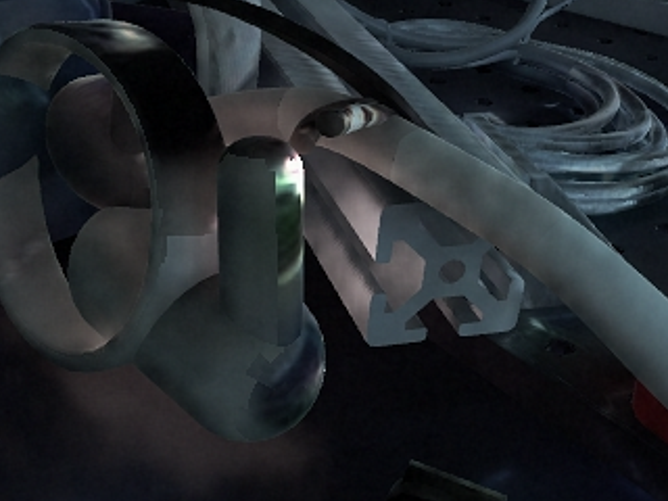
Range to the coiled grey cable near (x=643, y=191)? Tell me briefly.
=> The camera sees the coiled grey cable near (x=643, y=191) at a depth of 12.9in.
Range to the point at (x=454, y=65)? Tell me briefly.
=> The camera sees the point at (x=454, y=65) at a depth of 15.5in.
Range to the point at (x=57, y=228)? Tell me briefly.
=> The camera sees the point at (x=57, y=228) at a depth of 11.8in.
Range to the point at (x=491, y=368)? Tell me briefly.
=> The camera sees the point at (x=491, y=368) at a depth of 10.4in.
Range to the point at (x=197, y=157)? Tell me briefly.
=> The camera sees the point at (x=197, y=157) at a depth of 9.0in.
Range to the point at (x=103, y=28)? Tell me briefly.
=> The camera sees the point at (x=103, y=28) at a depth of 9.7in.
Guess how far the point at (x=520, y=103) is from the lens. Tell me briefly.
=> The point at (x=520, y=103) appears at a camera distance of 15.9in.
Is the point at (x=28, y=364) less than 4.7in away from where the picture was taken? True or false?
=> false
